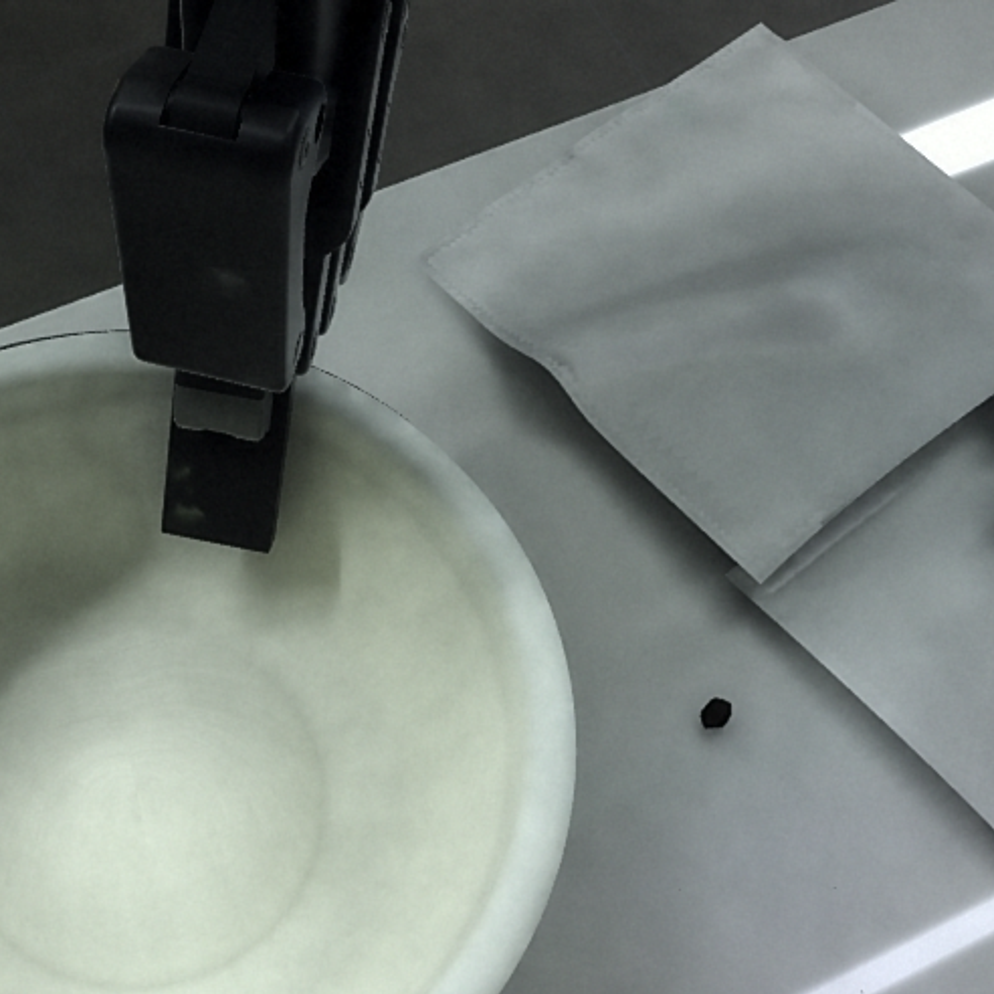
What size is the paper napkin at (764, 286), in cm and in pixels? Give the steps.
Physical span ≈ 11.8 cm
Endpoints: (596, 129), (930, 440)
Span in the image = √((930 − 596)² + (440 − 129)²) = 456 px
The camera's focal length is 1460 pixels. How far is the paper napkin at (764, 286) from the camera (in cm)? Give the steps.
Distance from the camera = focal length × physical span / span in the image = 1460 × 11.8 / 456 = 37.8 cm
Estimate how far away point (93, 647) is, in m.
0.307
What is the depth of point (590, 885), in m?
0.306
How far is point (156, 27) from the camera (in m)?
1.508
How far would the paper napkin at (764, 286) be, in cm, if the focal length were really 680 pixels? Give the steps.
Distance from the camera = focal length × physical span / span in the image = 680 × 11.8 / 456 = 17.6 cm
